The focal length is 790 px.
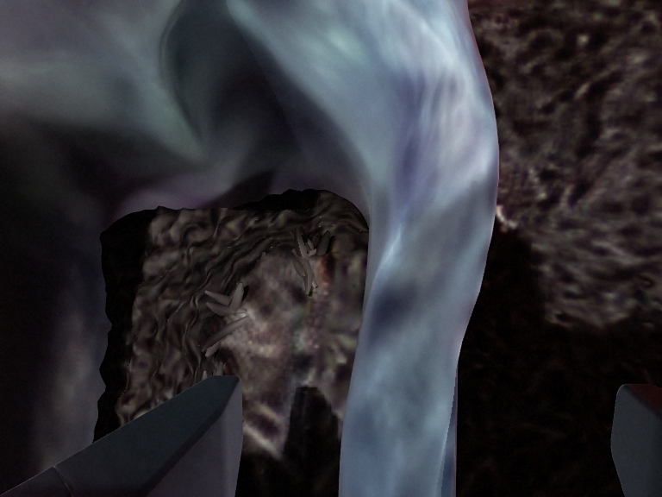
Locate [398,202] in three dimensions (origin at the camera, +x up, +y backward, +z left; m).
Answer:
(0.006, -0.095, -0.008)

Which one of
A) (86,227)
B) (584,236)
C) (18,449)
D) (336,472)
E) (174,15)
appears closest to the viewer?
(174,15)

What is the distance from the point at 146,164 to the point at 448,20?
0.085 metres

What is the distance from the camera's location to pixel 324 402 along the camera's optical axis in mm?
138

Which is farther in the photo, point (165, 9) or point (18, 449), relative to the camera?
point (18, 449)

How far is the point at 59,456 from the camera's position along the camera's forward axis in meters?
0.195

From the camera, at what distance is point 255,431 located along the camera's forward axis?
0.454 ft

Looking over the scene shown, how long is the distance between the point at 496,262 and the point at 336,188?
120 mm

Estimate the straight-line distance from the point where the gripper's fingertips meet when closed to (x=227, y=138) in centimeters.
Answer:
6.8

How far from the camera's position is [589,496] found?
0.780 feet

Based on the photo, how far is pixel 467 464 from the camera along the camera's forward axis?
0.804 ft

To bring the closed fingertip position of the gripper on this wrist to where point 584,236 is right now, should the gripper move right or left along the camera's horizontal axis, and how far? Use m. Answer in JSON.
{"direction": "right", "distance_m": 0.072}

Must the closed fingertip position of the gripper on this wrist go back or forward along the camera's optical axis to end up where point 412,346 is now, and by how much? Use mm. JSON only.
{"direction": "back", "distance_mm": 25}

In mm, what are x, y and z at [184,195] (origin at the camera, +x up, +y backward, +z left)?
(12, -185, 34)

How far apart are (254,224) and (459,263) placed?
0.101 meters

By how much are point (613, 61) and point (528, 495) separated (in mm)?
145

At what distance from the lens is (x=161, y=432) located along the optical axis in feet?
0.270

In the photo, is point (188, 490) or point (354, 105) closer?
point (188, 490)

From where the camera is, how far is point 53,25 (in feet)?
0.350

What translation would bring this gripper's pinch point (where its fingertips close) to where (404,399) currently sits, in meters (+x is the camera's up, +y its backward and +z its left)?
(0.007, 0.026, 0.005)

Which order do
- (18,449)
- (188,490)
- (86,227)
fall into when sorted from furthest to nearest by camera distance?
1. (86,227)
2. (18,449)
3. (188,490)

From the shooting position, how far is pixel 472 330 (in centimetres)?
26.5

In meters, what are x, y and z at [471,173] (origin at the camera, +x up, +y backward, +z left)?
(0.008, -0.086, -0.015)

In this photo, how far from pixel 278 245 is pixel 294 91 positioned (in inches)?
1.84

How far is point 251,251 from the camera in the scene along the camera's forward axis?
0.162 metres

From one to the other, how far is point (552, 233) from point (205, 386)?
198 millimetres
